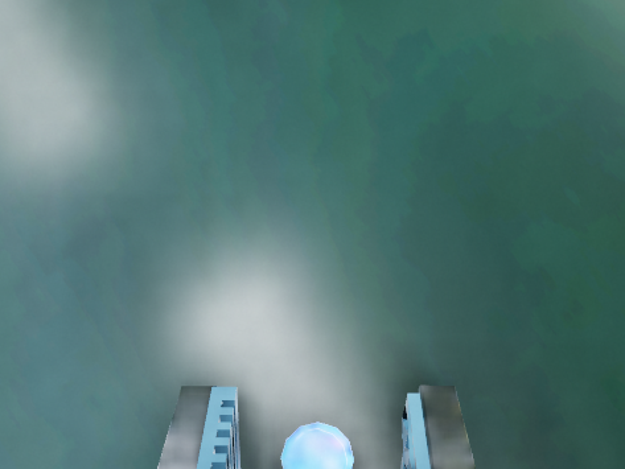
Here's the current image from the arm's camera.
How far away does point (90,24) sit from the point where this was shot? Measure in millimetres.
203

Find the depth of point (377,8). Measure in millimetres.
202

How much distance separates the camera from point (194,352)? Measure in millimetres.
190

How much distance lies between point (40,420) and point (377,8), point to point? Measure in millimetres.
101

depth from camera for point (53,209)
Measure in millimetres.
196

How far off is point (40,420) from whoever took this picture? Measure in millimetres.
189

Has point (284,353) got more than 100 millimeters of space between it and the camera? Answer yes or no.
Yes.

